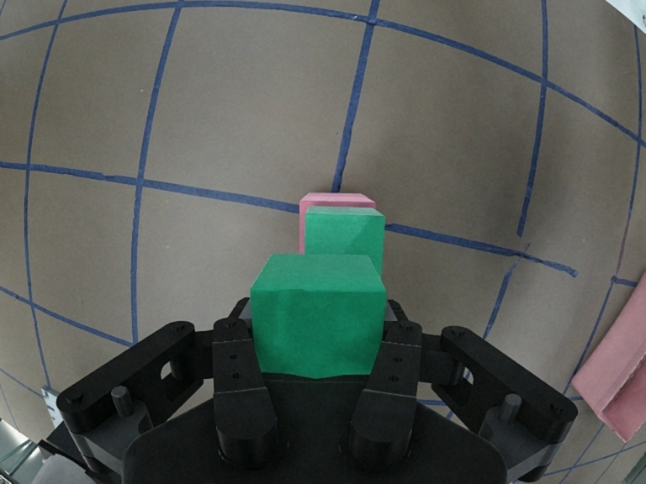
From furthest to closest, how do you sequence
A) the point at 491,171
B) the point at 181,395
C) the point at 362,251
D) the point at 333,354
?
the point at 491,171 → the point at 362,251 → the point at 333,354 → the point at 181,395

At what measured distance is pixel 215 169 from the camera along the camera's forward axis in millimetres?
347

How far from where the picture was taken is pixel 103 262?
37.1 cm

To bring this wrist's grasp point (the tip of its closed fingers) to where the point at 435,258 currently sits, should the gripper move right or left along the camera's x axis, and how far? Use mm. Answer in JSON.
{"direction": "right", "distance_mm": 137}

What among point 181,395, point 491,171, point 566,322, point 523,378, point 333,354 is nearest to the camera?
point 523,378

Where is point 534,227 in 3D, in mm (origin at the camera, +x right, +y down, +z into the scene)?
(280, -19, 358)

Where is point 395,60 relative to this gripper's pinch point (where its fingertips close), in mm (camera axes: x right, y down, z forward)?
(86, -241, 170)

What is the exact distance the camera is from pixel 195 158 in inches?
13.53

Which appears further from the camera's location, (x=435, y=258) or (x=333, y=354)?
(x=435, y=258)

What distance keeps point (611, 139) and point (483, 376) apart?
19.86 inches

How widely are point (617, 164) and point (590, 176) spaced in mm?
76

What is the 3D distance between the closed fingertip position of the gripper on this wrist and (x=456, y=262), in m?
0.274

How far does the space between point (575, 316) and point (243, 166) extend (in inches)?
20.97

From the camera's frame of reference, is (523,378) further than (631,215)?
No

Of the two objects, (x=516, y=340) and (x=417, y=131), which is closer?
(x=417, y=131)

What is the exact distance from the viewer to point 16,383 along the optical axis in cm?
43.4

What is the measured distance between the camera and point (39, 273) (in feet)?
1.235

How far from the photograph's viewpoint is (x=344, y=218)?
0.615 feet

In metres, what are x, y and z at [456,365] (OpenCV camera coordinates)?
(0.047, 0.043, 0.099)

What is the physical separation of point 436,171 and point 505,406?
31.8 centimetres

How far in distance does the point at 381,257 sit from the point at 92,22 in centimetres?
50.6

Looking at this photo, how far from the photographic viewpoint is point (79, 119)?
0.330 m

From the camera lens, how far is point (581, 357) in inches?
15.87

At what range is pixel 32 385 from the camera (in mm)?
430

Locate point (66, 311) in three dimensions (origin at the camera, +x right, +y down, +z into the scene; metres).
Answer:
(-0.411, 0.111, 0.388)

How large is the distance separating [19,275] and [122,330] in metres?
0.249

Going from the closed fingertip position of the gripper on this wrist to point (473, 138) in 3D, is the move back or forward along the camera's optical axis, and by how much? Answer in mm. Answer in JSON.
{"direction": "forward", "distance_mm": 187}
